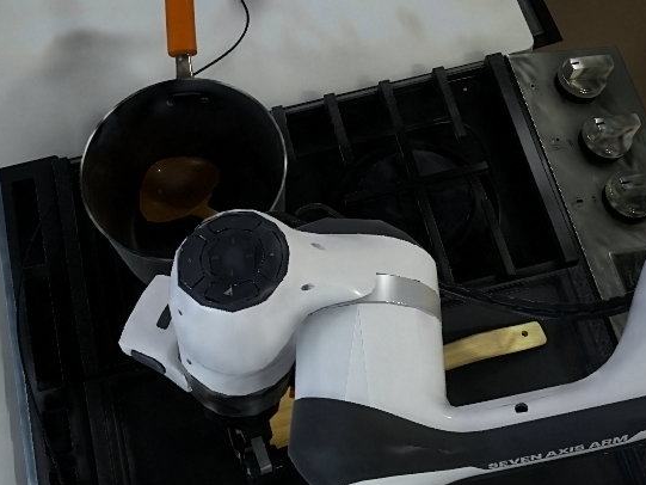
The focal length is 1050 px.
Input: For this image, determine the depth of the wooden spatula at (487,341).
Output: 974mm.
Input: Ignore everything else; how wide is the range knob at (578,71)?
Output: 52mm.
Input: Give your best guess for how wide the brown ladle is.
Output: 78mm.
